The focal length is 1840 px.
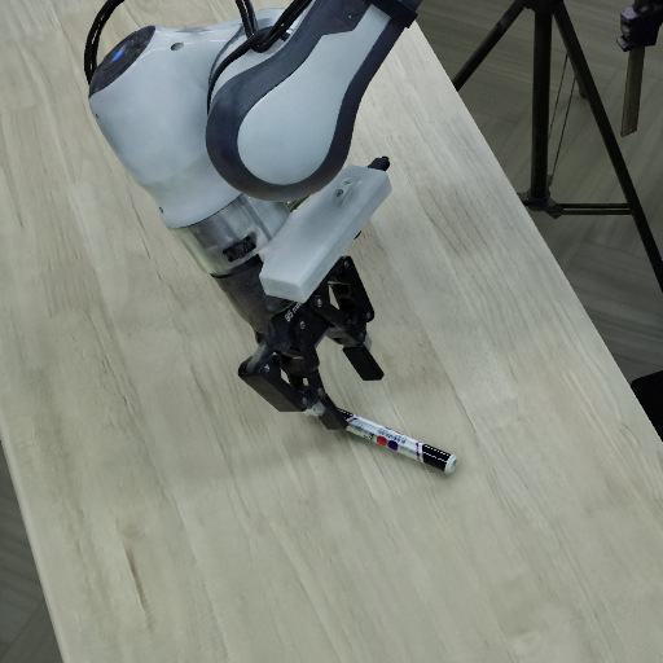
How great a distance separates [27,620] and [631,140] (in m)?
1.154

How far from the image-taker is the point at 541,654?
1.379 meters

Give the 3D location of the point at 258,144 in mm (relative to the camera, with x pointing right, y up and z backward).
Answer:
(-50, 127, -1255)

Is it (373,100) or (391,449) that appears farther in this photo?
(373,100)

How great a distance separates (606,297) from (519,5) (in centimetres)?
44.6

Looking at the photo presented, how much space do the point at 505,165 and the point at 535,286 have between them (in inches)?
44.24

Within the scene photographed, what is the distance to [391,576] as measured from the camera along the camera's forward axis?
4.698 feet

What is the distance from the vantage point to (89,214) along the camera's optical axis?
1.714m

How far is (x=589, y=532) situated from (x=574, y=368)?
169 millimetres

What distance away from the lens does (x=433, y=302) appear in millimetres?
1619

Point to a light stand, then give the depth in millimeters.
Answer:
[541, 53], 2384 millimeters

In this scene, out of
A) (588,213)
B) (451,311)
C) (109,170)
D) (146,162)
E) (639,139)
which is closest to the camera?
(146,162)

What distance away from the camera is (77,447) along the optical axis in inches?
60.33

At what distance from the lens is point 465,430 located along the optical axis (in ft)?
4.997

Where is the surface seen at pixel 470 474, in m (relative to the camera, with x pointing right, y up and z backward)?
(0.113, -0.116, -1.493)

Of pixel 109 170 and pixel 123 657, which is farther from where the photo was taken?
pixel 109 170

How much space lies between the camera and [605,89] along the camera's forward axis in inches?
111.25

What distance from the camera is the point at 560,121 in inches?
109.62
